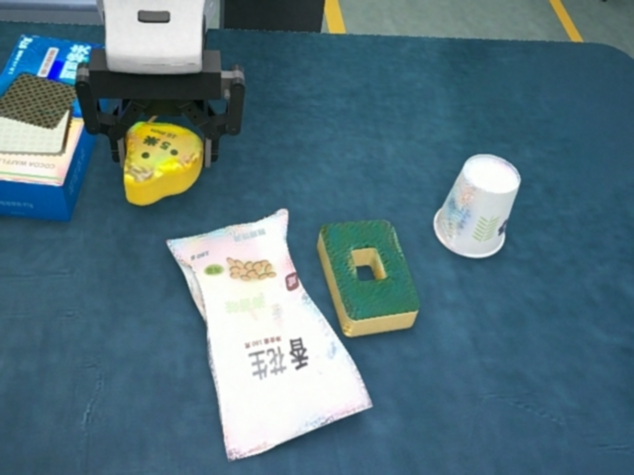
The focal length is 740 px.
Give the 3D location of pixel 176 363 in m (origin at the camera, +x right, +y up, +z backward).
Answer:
(-0.119, -0.107, -0.630)

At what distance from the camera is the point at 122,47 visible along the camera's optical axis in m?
0.489

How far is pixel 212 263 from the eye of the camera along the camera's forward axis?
2.140 ft

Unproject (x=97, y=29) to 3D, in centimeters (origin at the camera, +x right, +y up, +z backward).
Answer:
(-26.9, 25.5, -90.8)

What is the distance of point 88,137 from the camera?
2.467 ft

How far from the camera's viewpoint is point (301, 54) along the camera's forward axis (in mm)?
922

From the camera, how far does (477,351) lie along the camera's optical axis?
0.672 m

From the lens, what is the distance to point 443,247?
29.40 inches

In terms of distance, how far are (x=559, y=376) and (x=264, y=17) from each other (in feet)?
2.126

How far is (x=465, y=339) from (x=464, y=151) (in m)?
0.253

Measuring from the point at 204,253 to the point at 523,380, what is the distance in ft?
1.001

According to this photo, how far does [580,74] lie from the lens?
0.963 meters

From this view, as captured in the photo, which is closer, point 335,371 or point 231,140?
point 335,371

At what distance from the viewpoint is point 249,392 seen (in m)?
0.598

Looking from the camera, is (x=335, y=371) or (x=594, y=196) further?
(x=594, y=196)

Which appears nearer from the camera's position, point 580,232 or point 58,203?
point 58,203

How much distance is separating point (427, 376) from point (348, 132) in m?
0.314

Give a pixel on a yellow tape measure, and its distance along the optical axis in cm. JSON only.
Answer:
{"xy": [148, 179], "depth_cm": 64.3}

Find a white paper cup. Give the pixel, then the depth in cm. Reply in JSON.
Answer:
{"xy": [472, 218], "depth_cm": 70.9}

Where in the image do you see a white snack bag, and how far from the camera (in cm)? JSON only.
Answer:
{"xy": [258, 367], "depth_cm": 60.2}
